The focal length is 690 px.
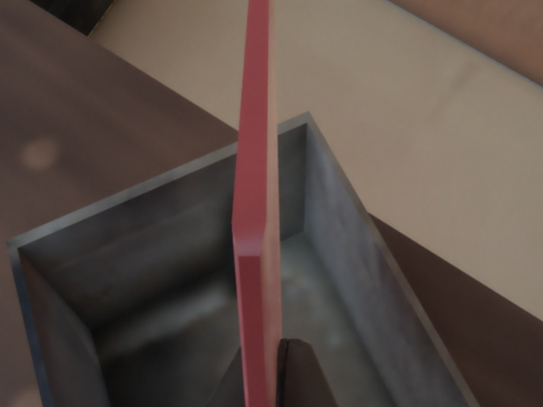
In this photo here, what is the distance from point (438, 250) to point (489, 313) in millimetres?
247

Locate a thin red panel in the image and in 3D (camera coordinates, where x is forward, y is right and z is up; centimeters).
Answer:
(261, 386), at (6.1, -0.1, -1.6)

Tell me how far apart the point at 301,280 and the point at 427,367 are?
7.6 centimetres

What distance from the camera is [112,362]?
22.8 centimetres

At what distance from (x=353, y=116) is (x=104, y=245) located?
370 mm

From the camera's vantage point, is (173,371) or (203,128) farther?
(203,128)

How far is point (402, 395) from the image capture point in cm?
20.6

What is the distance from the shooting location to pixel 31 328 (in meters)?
0.163

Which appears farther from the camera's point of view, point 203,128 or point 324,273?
point 203,128

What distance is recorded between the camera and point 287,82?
55.2 cm

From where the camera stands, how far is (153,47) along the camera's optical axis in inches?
22.55

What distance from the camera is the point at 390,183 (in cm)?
50.8

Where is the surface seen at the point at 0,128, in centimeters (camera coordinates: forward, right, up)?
(28.0, -10.9, 3.0)

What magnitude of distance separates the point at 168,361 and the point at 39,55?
0.487ft

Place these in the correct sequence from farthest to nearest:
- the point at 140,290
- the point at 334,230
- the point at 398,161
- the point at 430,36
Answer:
the point at 430,36 > the point at 398,161 > the point at 140,290 > the point at 334,230

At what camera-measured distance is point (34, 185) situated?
26.7 cm

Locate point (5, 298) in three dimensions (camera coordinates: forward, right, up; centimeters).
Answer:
(24.6, -9.4, -3.3)

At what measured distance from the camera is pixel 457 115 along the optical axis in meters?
0.533
